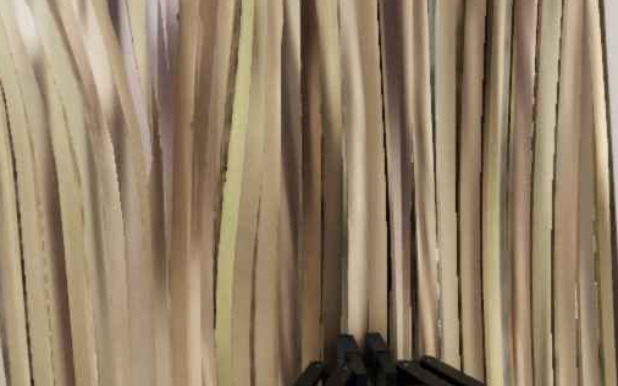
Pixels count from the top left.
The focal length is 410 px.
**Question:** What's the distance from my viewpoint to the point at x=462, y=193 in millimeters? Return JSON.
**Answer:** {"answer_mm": 186}

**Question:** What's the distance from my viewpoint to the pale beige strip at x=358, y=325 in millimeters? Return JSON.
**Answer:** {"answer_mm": 186}

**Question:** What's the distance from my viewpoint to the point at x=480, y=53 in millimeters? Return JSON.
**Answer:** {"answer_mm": 180}

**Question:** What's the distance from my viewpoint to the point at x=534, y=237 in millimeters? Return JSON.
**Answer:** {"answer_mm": 191}

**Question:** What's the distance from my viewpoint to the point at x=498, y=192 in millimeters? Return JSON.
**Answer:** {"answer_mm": 189}

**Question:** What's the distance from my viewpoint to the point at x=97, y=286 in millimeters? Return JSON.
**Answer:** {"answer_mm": 179}

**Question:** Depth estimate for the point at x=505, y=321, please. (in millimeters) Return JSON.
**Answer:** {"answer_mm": 199}

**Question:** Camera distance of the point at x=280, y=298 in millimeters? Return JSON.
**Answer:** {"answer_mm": 185}

